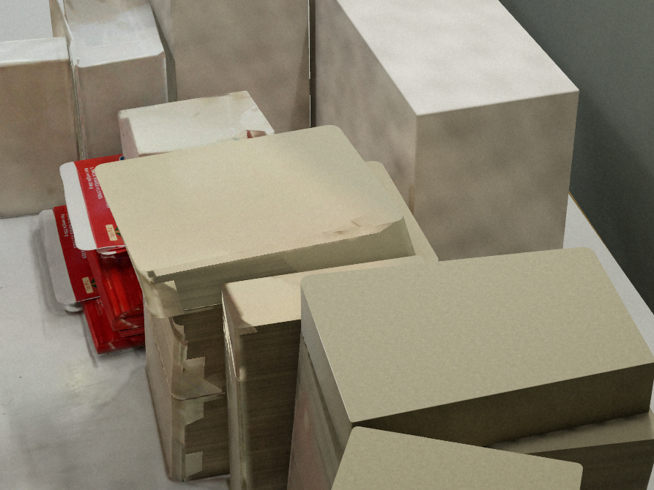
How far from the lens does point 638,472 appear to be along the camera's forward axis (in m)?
1.419

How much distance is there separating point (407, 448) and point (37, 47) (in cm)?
105.2

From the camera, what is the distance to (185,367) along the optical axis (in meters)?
1.646

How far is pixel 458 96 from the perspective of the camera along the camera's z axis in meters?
1.827

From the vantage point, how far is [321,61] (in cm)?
218.4

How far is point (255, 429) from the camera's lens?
1611mm

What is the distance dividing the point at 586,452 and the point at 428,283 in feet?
0.753

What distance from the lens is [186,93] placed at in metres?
2.182

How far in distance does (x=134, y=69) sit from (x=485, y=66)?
1.725 ft

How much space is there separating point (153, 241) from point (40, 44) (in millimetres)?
615

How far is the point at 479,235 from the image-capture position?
75.61 inches

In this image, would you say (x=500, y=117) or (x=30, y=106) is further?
(x=30, y=106)

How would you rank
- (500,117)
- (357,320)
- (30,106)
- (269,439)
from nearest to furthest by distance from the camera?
(357,320)
(269,439)
(500,117)
(30,106)

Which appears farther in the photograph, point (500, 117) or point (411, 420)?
point (500, 117)

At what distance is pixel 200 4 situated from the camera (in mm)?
2112

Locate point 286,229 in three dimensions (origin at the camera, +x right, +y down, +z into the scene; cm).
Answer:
(-4.4, -1.7, 163.7)

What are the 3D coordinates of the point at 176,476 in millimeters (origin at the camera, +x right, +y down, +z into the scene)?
(-174, 268, 1746)
